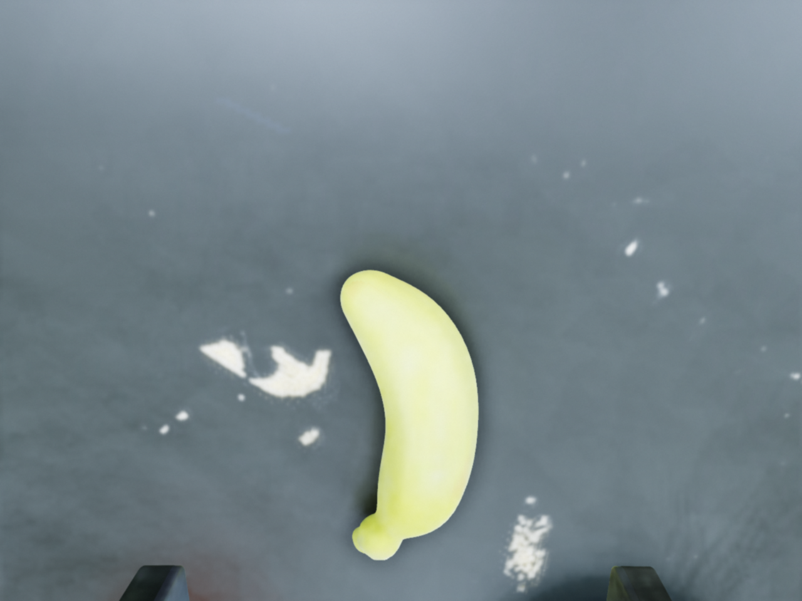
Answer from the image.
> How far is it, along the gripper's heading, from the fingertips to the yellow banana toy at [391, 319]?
5.3 cm
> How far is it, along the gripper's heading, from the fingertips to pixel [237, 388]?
7.5 cm
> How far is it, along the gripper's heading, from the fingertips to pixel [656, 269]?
7.4 cm
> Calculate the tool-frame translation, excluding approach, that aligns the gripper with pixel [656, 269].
right 7.7 cm / up 4.1 cm
